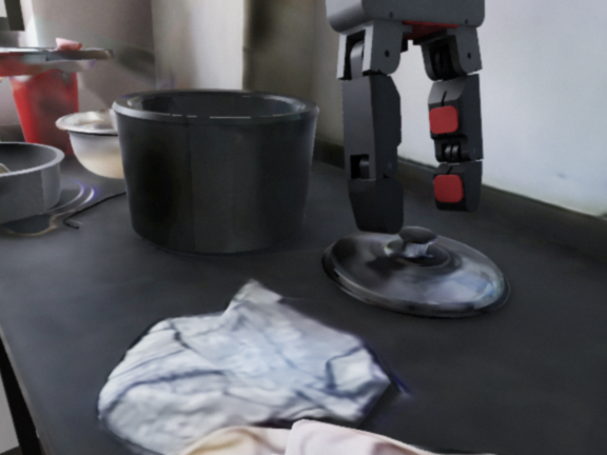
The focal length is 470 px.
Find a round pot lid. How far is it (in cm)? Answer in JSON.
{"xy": [371, 263], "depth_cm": 48.2}
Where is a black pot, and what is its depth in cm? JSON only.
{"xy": [209, 175], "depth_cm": 47.8}
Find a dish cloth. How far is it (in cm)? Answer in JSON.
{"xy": [329, 381], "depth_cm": 34.1}
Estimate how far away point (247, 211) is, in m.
0.504
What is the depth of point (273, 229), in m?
0.533
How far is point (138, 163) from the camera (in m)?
0.502
